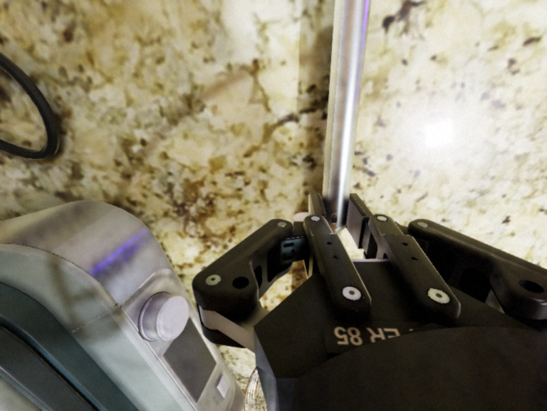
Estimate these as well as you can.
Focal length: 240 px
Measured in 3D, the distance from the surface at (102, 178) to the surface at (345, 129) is 18.1cm.
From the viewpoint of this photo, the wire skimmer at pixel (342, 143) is 13.6cm away.
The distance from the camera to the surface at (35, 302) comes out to 13.1cm.
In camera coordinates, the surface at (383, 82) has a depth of 15.0cm.
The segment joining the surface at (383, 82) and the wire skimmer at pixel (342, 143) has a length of 5.4cm.
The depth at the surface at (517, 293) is 7.8cm.
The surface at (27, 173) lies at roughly 18.8cm from the camera.
